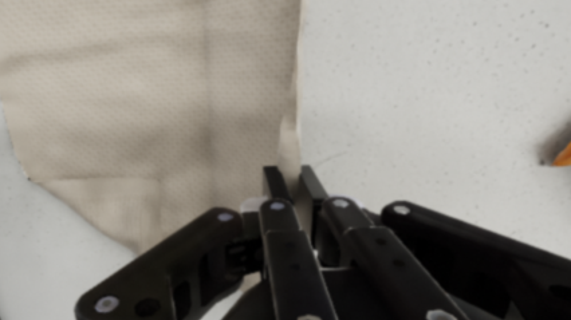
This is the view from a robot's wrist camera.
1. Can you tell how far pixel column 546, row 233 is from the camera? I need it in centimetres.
37.9
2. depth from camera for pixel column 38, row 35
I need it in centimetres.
26.3
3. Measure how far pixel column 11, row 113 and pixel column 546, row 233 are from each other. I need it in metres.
0.481
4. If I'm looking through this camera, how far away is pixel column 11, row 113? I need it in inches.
11.0
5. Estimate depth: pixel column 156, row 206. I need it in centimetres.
32.2
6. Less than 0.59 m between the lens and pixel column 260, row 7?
Yes.
